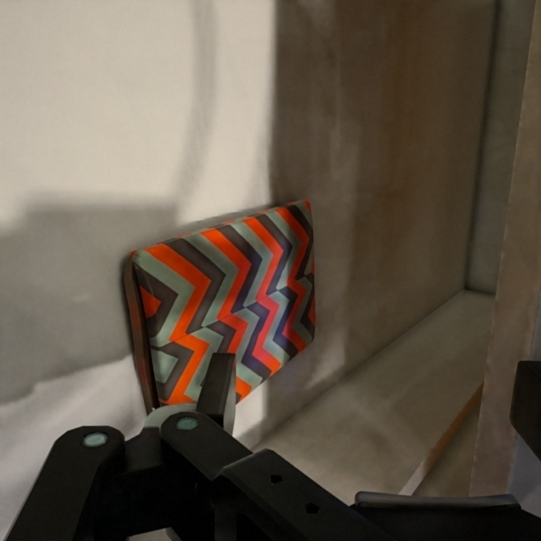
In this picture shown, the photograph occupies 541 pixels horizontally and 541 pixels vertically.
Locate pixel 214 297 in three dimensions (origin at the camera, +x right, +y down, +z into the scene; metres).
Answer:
(-0.021, 0.010, 0.192)

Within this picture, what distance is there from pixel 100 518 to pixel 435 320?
0.367m

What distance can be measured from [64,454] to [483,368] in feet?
0.997

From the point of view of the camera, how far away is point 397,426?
273 millimetres

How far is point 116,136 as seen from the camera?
0.161 metres

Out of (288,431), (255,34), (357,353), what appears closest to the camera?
(255,34)

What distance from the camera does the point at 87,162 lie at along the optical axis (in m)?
0.154

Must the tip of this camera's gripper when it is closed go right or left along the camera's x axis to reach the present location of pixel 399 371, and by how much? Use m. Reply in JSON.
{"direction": "right", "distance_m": 0.053}

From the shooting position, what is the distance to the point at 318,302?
0.281 m

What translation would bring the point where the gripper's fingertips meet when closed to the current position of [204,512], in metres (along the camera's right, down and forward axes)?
(-0.046, 0.020, -0.058)

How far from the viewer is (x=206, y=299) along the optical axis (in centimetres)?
18.8

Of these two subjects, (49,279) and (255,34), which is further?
(255,34)

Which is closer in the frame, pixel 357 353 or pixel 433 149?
pixel 357 353

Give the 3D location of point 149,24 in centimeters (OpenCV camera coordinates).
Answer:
(-3.9, -7.8, 16.4)

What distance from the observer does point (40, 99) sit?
0.140 m

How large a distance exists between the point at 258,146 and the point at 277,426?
144 millimetres

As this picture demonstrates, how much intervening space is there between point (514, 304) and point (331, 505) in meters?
0.144

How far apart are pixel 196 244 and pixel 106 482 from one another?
0.097 meters

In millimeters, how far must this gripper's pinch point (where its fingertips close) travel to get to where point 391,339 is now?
218

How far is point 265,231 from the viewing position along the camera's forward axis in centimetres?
21.4

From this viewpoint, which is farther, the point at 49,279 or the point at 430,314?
the point at 430,314

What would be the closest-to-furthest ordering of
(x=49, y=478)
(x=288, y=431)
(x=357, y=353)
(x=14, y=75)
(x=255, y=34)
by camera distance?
(x=49, y=478), (x=14, y=75), (x=255, y=34), (x=288, y=431), (x=357, y=353)

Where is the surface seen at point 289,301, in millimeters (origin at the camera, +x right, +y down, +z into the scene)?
(9, 15, 237)

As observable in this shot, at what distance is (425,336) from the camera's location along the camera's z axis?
0.395 m

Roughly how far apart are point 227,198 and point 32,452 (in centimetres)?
11.3

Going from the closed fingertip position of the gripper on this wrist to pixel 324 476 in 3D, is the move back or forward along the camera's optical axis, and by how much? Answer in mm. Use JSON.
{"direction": "forward", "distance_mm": 62}

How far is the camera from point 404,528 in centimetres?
8.7
